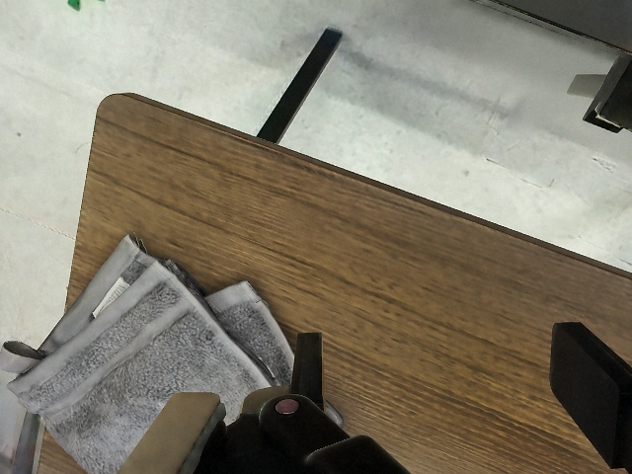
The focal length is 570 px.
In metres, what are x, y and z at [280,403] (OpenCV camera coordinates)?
(-0.007, 0.035, 0.118)

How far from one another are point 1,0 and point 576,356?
50.19 inches

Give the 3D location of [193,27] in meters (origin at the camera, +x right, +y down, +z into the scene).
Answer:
(-0.225, -0.384, 1.036)

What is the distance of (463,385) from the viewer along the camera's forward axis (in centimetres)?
34.9

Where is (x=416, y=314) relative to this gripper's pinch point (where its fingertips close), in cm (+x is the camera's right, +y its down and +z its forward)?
(2.6, 1.3, 17.3)

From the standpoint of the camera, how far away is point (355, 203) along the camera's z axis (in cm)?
33.1

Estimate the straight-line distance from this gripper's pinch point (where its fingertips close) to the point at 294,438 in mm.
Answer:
74

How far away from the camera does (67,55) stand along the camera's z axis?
1107 millimetres

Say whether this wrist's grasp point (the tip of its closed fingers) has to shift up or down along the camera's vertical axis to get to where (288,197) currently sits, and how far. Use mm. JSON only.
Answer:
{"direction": "up", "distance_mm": 57}

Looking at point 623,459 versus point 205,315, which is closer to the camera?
point 623,459

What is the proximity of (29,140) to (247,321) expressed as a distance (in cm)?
102.1

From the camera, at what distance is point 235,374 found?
14.22 inches

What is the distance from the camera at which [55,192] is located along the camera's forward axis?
1.203 meters

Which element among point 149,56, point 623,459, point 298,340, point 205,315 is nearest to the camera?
point 623,459

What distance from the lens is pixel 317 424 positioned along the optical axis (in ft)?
0.363

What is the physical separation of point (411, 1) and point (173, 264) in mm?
751

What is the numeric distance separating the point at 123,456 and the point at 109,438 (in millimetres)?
19

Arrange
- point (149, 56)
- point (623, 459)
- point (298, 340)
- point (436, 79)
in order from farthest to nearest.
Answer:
point (149, 56), point (436, 79), point (298, 340), point (623, 459)

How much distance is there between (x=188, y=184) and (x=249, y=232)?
1.91 inches

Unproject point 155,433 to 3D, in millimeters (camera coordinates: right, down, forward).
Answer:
(-29, 35, 102)

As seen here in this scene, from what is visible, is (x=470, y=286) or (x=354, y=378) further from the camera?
(x=354, y=378)

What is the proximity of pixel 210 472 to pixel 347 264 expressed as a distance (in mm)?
239

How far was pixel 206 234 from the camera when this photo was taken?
359 millimetres

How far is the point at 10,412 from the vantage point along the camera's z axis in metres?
1.418

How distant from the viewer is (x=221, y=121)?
1076 mm

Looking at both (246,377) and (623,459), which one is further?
(246,377)

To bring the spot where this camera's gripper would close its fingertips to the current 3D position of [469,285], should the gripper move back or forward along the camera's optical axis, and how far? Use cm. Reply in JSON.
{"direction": "forward", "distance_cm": 16.0}
